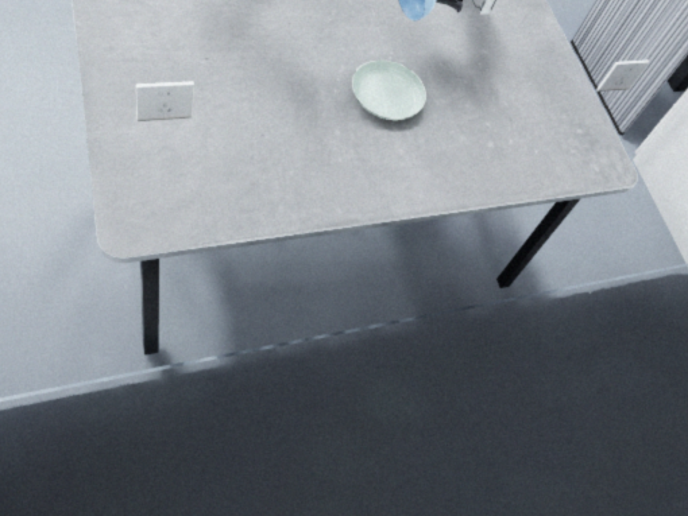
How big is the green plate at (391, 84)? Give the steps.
True size ≈ 19.2 cm
Opposite edges: (353, 90), (424, 90)
Apparent size = 424 − 353 = 71 px
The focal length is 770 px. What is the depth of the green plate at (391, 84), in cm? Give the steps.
Depth = focal length × true size / apparent size = 770 × 19.2 / 71 = 208.2 cm
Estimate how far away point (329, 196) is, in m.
1.791
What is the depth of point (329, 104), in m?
1.941
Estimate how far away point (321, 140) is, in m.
1.871
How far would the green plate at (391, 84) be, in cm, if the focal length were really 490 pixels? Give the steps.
Depth = focal length × true size / apparent size = 490 × 19.2 / 71 = 132.5 cm
